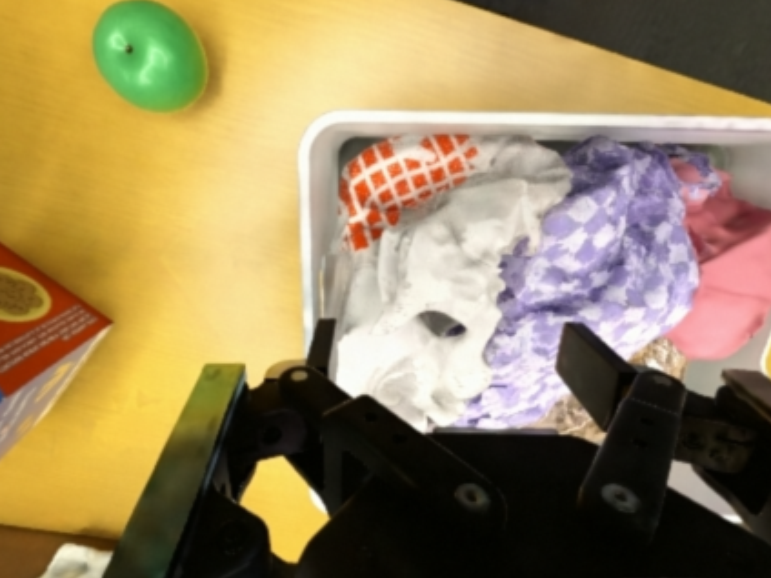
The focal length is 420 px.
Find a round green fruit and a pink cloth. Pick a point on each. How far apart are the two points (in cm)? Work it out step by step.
Round green fruit: at (142, 75), depth ≈ 29.9 cm
Pink cloth: at (731, 229), depth ≈ 33.1 cm
Gap in the image plane ≈ 46.4 cm
Depth gap = 33.1 - 29.9 = 3.2 cm
Straight-line distance = √(gap in the image plane² + depth gap²) = √(46.4² + 3.2²) = 46.5 cm
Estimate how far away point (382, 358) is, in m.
0.269
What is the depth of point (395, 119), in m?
0.224
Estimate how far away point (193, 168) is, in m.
0.389
